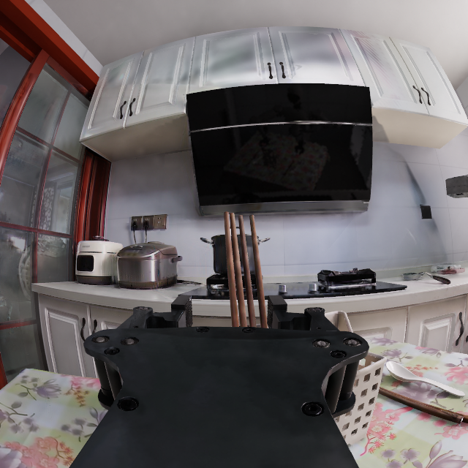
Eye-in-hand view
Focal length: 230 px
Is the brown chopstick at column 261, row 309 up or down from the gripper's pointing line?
Down.

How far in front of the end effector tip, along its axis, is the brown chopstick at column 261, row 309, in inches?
3.7 in.

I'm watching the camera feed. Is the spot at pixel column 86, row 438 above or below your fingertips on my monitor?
Below.

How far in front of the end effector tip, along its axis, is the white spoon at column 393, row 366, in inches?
6.8 in.

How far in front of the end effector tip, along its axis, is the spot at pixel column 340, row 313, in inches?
5.0 in.

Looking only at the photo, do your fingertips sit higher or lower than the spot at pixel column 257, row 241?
Lower.

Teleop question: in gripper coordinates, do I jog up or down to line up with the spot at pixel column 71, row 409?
Down.

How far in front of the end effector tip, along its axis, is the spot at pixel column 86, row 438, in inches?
1.1 in.

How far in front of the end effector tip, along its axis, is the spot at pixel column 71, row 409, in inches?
2.9 in.

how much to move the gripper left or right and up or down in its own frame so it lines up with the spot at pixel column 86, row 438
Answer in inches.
6.7 in left, then 7.8 in down.

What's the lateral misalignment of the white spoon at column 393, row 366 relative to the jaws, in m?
0.288 m right.

